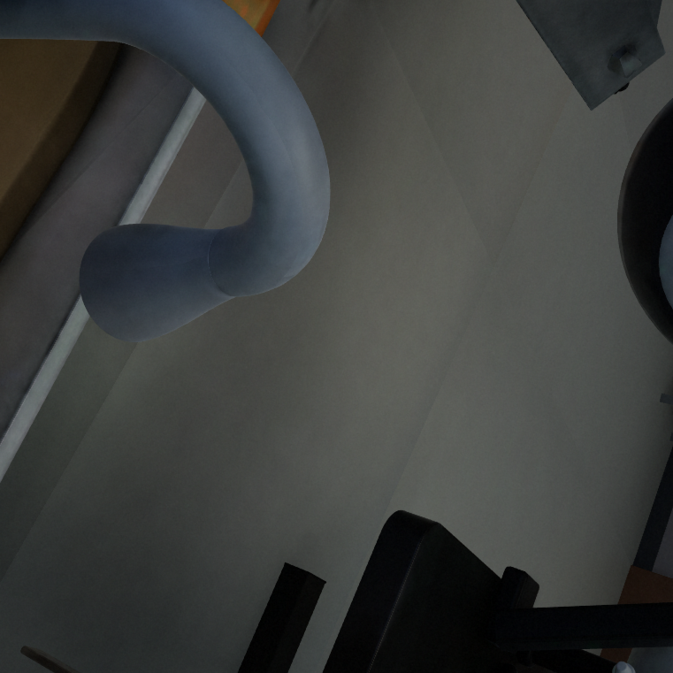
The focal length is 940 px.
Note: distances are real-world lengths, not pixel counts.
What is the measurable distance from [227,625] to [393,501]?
21.71 inches

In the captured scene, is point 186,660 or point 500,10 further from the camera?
point 500,10

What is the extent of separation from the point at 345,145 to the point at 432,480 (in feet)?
2.98

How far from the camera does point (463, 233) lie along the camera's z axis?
2.08m

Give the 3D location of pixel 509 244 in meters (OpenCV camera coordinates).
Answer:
(0.422, -0.224, 2.301)

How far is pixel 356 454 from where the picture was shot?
188.5cm

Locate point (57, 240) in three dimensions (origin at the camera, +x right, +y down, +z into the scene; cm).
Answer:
(-14.8, -5.1, 50.1)

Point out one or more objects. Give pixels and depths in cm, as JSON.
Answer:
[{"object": "grey faucet", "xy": [176, 263], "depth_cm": 27.2}]

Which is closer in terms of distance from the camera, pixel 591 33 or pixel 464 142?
pixel 591 33

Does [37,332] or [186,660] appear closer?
[37,332]

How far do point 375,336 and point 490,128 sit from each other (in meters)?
0.58

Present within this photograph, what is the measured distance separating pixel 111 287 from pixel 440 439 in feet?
6.42

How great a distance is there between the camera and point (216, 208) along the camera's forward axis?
138.8cm

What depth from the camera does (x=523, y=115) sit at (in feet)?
7.26

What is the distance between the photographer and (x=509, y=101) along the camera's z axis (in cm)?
213.9

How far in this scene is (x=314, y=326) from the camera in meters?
1.67

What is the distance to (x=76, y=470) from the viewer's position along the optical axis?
1.26 m

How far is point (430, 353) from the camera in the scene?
206.3 cm
